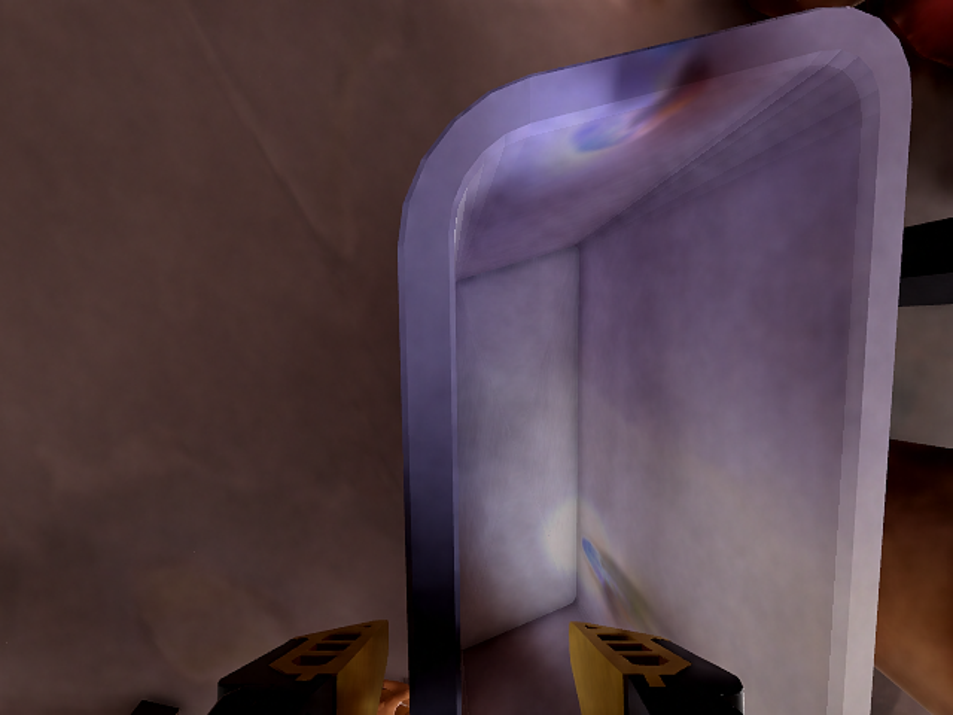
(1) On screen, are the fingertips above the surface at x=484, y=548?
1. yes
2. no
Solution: 2. no
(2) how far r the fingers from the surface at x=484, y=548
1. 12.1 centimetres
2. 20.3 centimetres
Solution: 2. 20.3 centimetres
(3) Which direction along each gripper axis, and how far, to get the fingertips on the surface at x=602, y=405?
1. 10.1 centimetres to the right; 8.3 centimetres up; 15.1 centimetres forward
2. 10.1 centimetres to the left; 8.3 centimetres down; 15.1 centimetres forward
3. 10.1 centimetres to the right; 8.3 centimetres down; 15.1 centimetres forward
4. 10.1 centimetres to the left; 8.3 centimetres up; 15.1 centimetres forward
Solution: 1. 10.1 centimetres to the right; 8.3 centimetres up; 15.1 centimetres forward
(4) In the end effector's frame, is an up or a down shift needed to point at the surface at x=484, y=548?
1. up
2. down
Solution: 2. down
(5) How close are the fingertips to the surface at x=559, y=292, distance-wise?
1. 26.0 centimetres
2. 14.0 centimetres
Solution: 1. 26.0 centimetres
